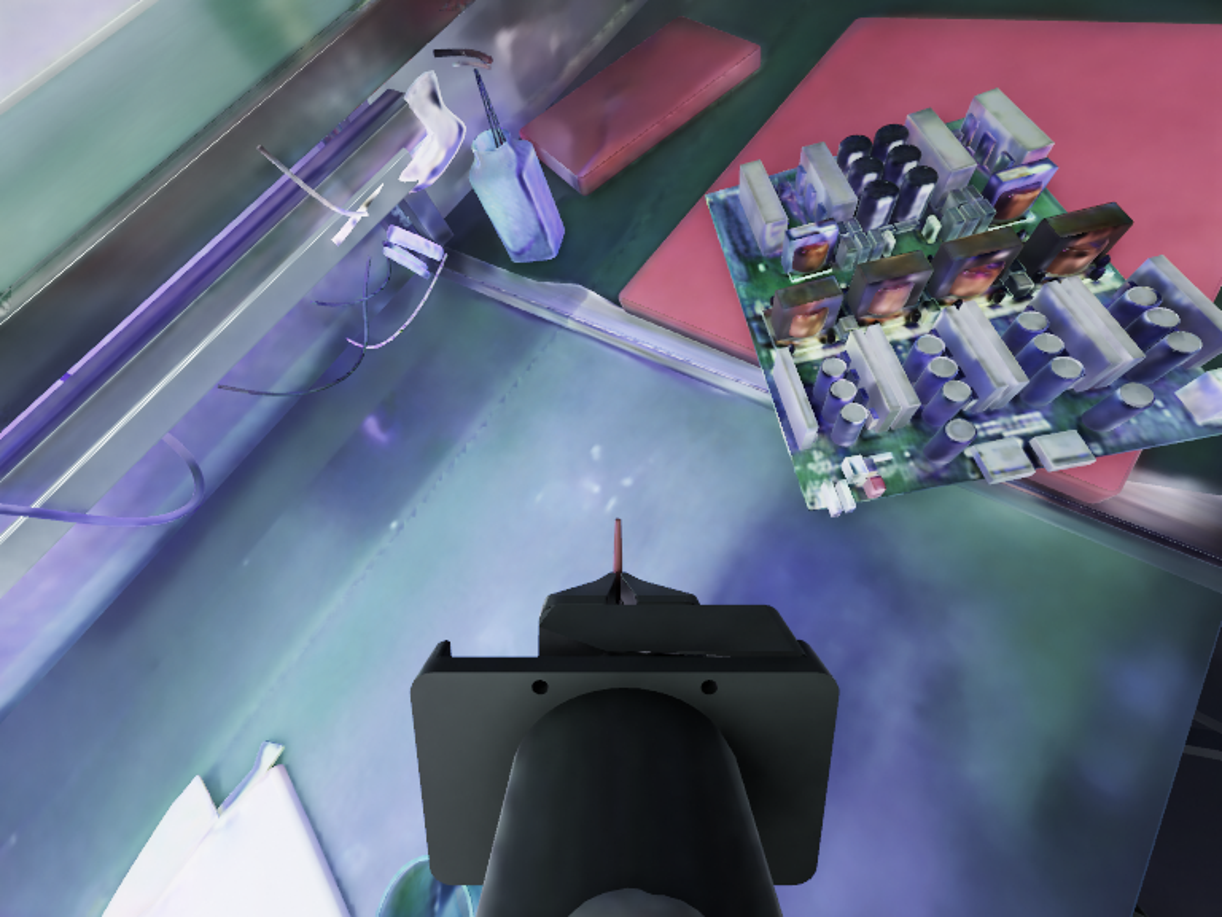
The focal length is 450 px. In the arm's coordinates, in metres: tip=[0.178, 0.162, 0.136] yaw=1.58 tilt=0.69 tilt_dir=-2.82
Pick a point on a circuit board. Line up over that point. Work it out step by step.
Circuit board: at (864, 303)
Going straight down, the gripper lands at: (662, 616)
Error right in the image ≈ 0.173 m
Error up in the image ≈ 0.216 m
Image right, in the arm's axes = (cos(yaw), sin(yaw)) = (cos(1.58), sin(1.58)) = (-0.009, 1.000)
Image up, in the arm's axes = (-sin(yaw), cos(yaw)) = (-1.000, -0.009)
Move = error right × image right + error up × image up = 0.173 × (-0.009, 1.000) + 0.216 × (-1.000, -0.009) = (-0.218, 0.171) m
Target = tip + move = (0.178, 0.162) + (-0.218, 0.171) = (-0.040, 0.333) m
Length of the move = √((-0.218)² + 0.171²) = 0.277 m
Already lined up (within 0.02 m)? 0.277 ≥ 0.02, so no
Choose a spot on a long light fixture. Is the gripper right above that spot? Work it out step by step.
Long light fixture: at (408, 126)
Going straight down, the gripper lands at: (662, 616)
Error right in the image ≈ -0.099 m
Error up in the image ≈ 0.241 m
Image right, in the arm's axes = (cos(yaw), sin(yaw)) = (cos(1.58), sin(1.58)) = (-0.009, 1.000)
Image up, in the arm's axes = (-sin(yaw), cos(yaw)) = (-1.000, -0.009)
Move = error right × image right + error up × image up = -0.099 × (-0.009, 1.000) + 0.241 × (-1.000, -0.009) = (-0.240, -0.101) m
Target = tip + move = (0.178, 0.162) + (-0.240, -0.101) = (-0.062, 0.061) m
Length of the move = √((-0.240)² + (-0.101)²) = 0.260 m
Lined up (within 0.02 m)? 0.260 ≥ 0.02, so no
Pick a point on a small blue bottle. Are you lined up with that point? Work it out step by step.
Small blue bottle: at (524, 223)
Going straight down, the gripper lands at: (662, 616)
Error right in the image ≈ -0.128 m
Error up in the image ≈ 0.408 m
Image right, in the arm's axes = (cos(yaw), sin(yaw)) = (cos(1.58), sin(1.58)) = (-0.009, 1.000)
Image up, in the arm's axes = (-sin(yaw), cos(yaw)) = (-1.000, -0.009)
Move = error right × image right + error up × image up = -0.128 × (-0.009, 1.000) + 0.408 × (-1.000, -0.009) = (-0.407, -0.132) m
Target = tip + move = (0.178, 0.162) + (-0.407, -0.132) = (-0.229, 0.030) m
Length of the move = √((-0.407)² + (-0.132)²) = 0.428 m
Lined up (within 0.02 m)? 0.428 ≥ 0.02, so no
